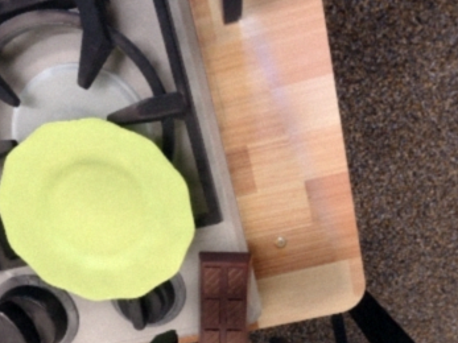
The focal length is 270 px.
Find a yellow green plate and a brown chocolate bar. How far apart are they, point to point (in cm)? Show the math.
Yellow green plate: at (130, 201), depth ≈ 14.0 cm
Brown chocolate bar: at (219, 275), depth ≈ 15.8 cm
Gap across the image ≈ 6.3 cm
Depth gap = 15.8 - 14.0 = 1.8 cm
Total distance = √(gap across the image² + depth gap²) = √(6.3² + 1.8²) = 6.6 cm
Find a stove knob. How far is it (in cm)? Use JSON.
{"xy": [29, 309], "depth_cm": 16.6}
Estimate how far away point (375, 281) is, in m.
0.756
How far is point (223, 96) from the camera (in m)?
0.162
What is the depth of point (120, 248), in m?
0.146
